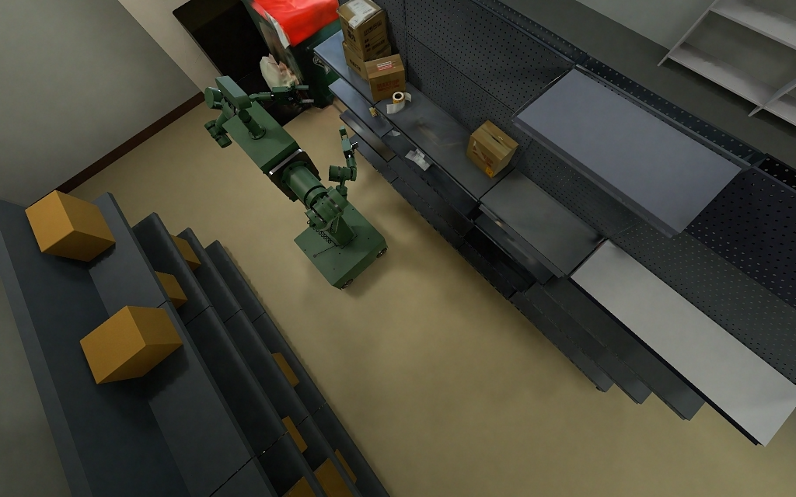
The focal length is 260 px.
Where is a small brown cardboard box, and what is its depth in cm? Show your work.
Location: (379, 76)
Opposite edges: (368, 82), (404, 73)
Span in the image = √((404 − 368)² + (82 − 73)²) = 37 px
True span ≈ 21.5 cm
Distance = focal length × true span ÷ span in the image = 260 × 21.5 ÷ 37 = 151.1 cm
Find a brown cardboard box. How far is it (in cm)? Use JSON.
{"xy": [359, 29], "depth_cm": 141.2}
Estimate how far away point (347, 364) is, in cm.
221.2
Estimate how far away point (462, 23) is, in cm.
113.1
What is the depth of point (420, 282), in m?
2.36
